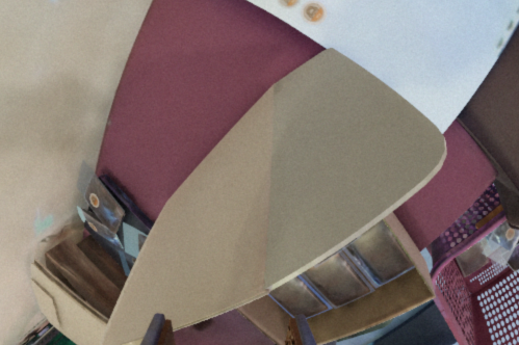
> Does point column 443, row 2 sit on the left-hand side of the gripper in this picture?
nope
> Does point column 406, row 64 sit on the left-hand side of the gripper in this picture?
nope
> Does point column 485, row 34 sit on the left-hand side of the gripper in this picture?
nope
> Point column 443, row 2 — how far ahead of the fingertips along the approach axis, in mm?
166 mm
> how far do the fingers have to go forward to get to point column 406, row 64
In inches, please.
7.9 in
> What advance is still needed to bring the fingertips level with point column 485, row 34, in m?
0.148 m
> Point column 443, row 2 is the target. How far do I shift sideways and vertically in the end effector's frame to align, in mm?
right 260 mm and up 259 mm
